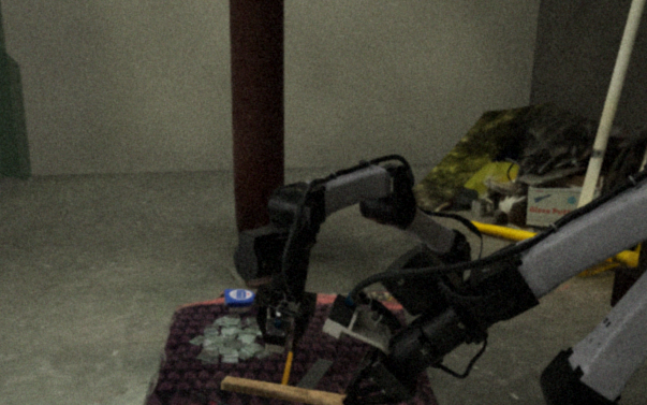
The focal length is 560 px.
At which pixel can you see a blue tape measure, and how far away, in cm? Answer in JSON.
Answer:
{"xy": [235, 304], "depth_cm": 119.0}

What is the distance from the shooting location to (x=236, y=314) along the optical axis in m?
1.19

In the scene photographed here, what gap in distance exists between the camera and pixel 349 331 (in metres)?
0.71

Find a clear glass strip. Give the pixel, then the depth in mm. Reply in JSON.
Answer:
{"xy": [309, 378], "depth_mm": 954}

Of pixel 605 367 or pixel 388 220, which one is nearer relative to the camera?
pixel 605 367

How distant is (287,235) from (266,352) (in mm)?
297

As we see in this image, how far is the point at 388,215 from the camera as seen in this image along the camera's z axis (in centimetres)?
104.6

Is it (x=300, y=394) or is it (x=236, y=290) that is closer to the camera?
(x=300, y=394)

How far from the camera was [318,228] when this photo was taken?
88.3cm

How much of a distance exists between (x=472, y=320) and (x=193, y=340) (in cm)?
59.2

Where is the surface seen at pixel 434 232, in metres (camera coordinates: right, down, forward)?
(0.232, 0.063, 1.177)

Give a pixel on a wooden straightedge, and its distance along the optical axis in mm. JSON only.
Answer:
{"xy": [295, 394], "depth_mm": 763}

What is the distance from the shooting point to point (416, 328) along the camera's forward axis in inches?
27.32

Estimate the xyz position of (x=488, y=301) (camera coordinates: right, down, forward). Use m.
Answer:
(0.186, 0.111, 0.631)

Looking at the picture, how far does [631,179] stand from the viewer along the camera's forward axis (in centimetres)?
61.8

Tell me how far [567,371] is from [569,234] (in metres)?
0.17

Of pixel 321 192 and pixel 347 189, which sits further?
pixel 347 189

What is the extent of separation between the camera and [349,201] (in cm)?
95.7

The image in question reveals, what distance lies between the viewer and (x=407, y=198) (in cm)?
104.3

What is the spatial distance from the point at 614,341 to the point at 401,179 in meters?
0.47
